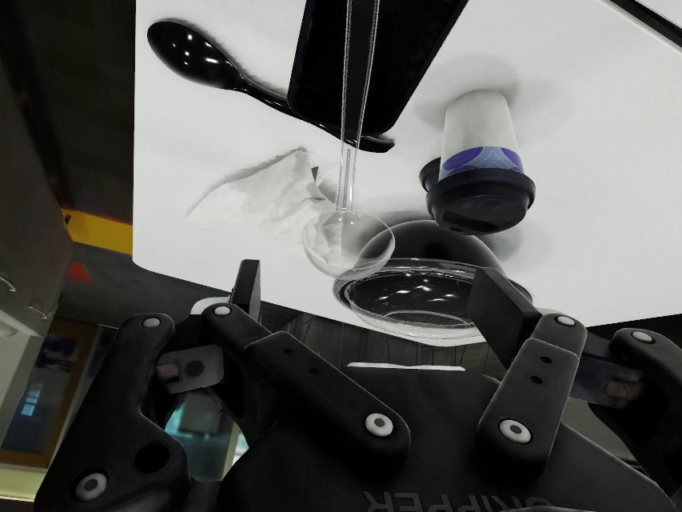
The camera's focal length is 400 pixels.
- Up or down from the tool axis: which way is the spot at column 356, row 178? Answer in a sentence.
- In the end effector's frame, the vertical direction toward the spot at column 356, row 178 is down.
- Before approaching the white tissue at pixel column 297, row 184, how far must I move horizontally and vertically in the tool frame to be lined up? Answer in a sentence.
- The in-plane displacement from the gripper axis to the white tissue at pixel column 297, row 184 amounts to 2.8 centimeters to the left and 4.5 centimeters down.
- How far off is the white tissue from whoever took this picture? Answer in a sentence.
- The image puts the white tissue at a depth of 48.1 centimeters.
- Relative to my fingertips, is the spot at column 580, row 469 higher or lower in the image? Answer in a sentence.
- In the image, the spot at column 580, row 469 appears lower than the fingertips.
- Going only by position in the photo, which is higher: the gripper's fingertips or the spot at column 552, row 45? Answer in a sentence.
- In the photo, the spot at column 552, row 45 appears higher than the gripper's fingertips.
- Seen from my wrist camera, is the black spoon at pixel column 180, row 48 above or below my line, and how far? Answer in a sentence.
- In the gripper frame, the vertical correction needed to align with the black spoon at pixel column 180, row 48 is 9.4 centimeters up.
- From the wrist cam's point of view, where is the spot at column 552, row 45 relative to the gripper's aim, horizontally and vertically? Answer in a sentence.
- Relative to where the gripper currently aims, the spot at column 552, row 45 lies 15.6 centimeters to the right and 9.4 centimeters up.
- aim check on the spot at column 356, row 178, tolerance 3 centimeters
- no
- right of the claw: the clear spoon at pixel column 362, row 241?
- yes
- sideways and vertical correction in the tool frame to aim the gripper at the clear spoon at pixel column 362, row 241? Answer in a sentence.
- The in-plane displacement from the gripper axis to the clear spoon at pixel column 362, row 241 amounts to 1.5 centimeters to the right and 2.2 centimeters down.
